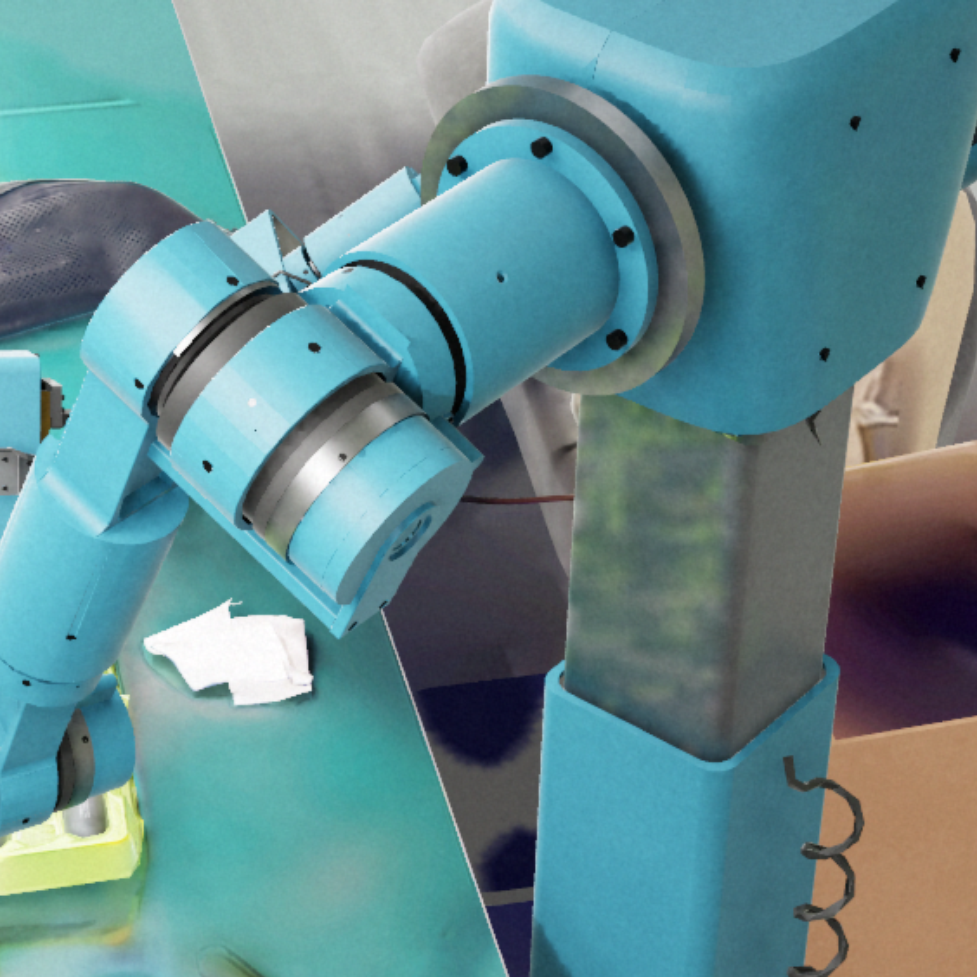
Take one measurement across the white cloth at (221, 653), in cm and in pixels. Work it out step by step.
Physical span ≈ 9.1 cm
Opposite edges: (171, 661), (306, 642)
Apparent span = √((306 − 171)² + (661 − 642)²) = 136 px
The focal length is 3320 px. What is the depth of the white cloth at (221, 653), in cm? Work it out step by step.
Distance from the camera = focal length × physical span ÷ apparent span = 3320 × 9.1 ÷ 136 = 222.1 cm
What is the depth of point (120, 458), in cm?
163.5
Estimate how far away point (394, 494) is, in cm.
153.3
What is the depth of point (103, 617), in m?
1.717
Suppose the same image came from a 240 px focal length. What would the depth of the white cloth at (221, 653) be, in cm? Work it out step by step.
Distance from the camera = focal length × physical span ÷ apparent span = 240 × 9.1 ÷ 136 = 16.1 cm
